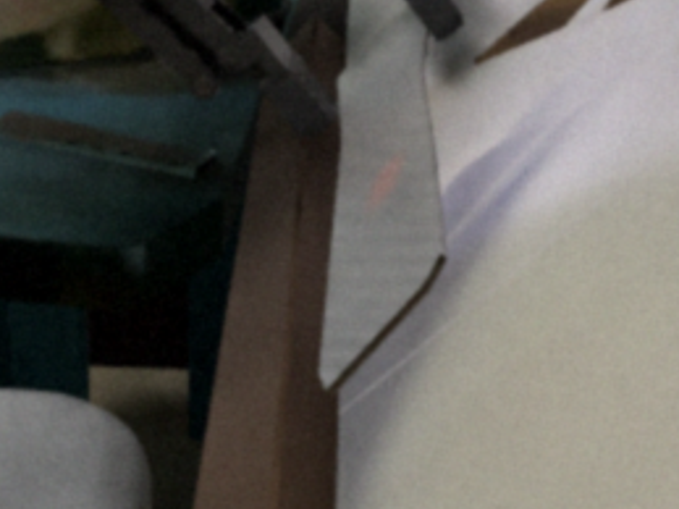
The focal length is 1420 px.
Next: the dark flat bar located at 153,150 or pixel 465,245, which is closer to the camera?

Pixel 465,245.

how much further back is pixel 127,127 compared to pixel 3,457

149 mm.

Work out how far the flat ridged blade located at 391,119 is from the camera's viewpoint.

317 mm.

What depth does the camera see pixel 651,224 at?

233 mm.

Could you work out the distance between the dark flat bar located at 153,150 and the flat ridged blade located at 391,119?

415 mm.

